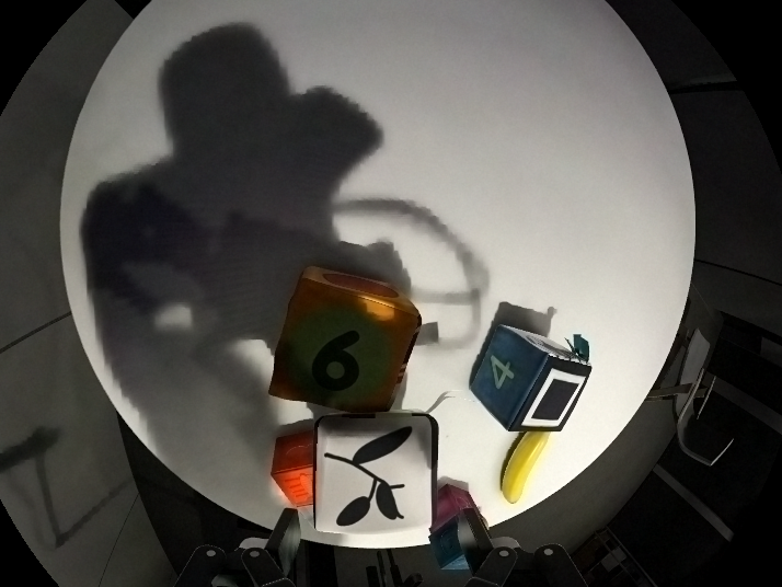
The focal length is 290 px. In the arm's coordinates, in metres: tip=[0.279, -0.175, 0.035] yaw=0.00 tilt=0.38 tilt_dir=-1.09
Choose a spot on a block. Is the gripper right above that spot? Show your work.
Block: at (538, 383)
Spot straight below the gripper: (374, 491)
Offset right in the picture ≈ 0.143 m
Offset up in the picture ≈ 0.031 m
Picture right, in the arm's axes = (cos(yaw), sin(yaw)) = (cos(0.00), sin(0.00)) = (1.000, 0.000)
Picture up, in the arm's axes = (-sin(yaw), cos(yaw)) = (0.000, 1.000)
Move = offset right · picture right + offset up · picture up = 0.143 · (1.000, 0.000) + 0.031 · (0.000, 1.000) = (0.143, 0.031) m
Goal = tip + move = (0.279, -0.175) + (0.143, 0.031) = (0.422, -0.144) m
Distance to move = √(0.143² + 0.031²) = 0.146 m
Lined up (within 0.02 m)? 0.146 ≥ 0.02, so no
